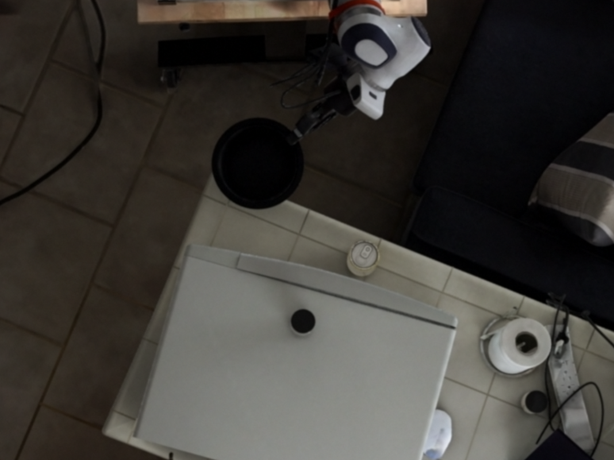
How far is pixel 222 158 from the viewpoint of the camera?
4.766m

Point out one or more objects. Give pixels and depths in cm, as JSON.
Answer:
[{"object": "black bowl", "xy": [257, 156], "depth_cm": 478.7}, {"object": "white microwave", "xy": [347, 440], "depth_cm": 447.2}, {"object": "paper towel roll", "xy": [525, 331], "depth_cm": 451.9}, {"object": "spice jar", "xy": [532, 405], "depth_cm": 470.1}, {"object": "striped pillow", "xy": [586, 204], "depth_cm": 501.3}, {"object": "soda can", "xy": [367, 252], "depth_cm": 467.6}]

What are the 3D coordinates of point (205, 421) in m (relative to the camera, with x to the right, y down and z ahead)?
(-0.187, 0.353, 4.473)

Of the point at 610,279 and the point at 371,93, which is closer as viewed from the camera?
the point at 371,93

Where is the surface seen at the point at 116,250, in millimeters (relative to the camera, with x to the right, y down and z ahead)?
(-451, 49, 5752)

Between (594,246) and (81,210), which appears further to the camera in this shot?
(81,210)

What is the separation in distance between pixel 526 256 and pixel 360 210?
71.7cm

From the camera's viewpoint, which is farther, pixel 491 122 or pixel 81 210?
pixel 81 210

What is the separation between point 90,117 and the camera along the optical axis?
578.1cm

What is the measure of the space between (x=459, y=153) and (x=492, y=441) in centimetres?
80.6

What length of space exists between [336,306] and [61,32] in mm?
1576

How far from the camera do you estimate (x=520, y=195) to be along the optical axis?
533.0 centimetres

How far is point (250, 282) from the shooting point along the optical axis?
4.500 m

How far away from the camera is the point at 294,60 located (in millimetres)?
5609

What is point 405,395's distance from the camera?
4.482 m

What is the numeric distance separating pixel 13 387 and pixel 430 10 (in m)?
1.341

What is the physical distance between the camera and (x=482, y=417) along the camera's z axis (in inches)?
188.56

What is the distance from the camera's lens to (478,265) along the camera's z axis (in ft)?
16.883
